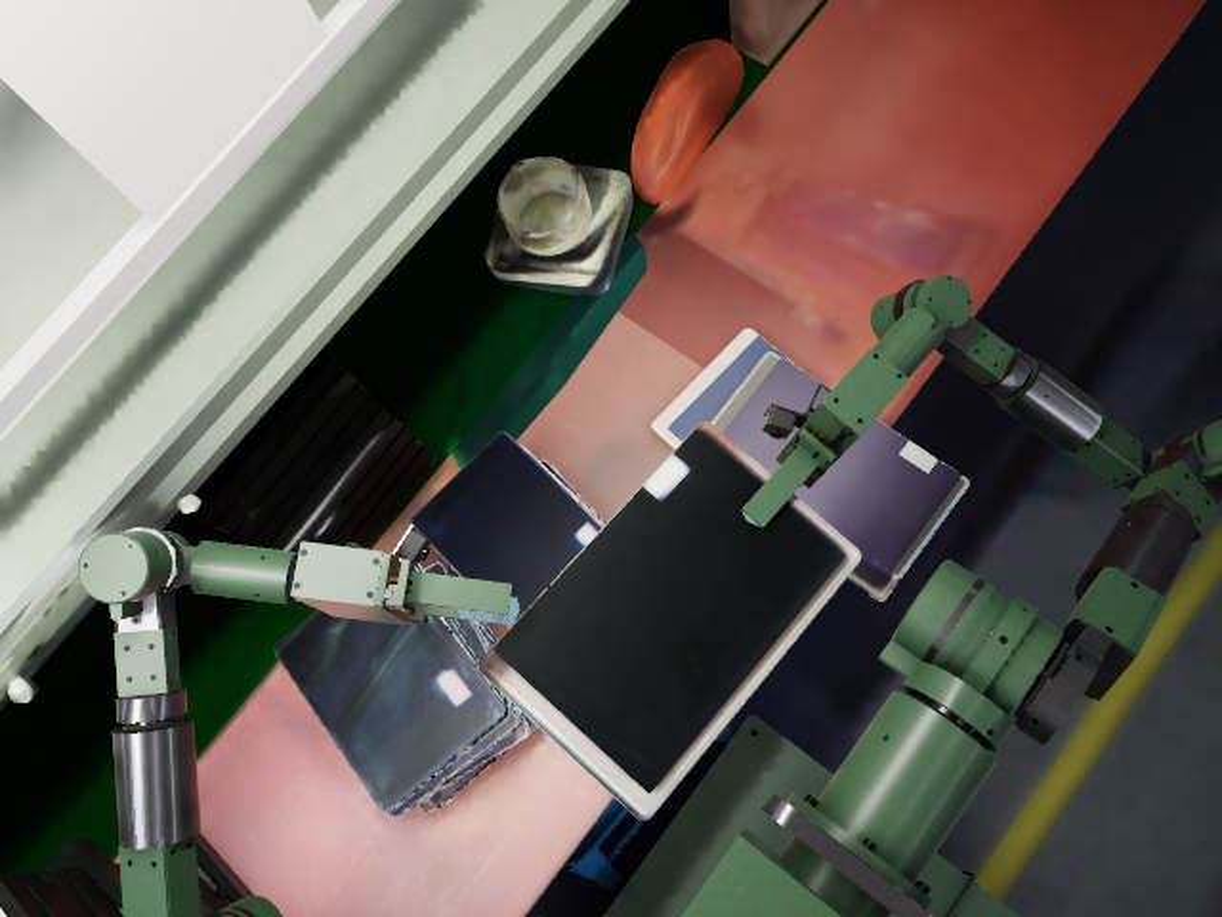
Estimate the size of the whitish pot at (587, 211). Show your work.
Real size ≈ 17.4 cm
Edges: (496, 213), (623, 240)
Apparent size = √((623 − 496)² + (240 − 213)²) = 130 px
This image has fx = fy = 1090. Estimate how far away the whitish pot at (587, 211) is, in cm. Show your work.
Depth = focal length × real size / apparent size = 1090 × 17.4 / 130 = 145.9 cm
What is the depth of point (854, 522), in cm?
128.6
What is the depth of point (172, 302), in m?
1.047
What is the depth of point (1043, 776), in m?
1.823
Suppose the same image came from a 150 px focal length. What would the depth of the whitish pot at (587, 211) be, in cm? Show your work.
Depth = focal length × real size / apparent size = 150 × 17.4 / 130 = 20.1 cm
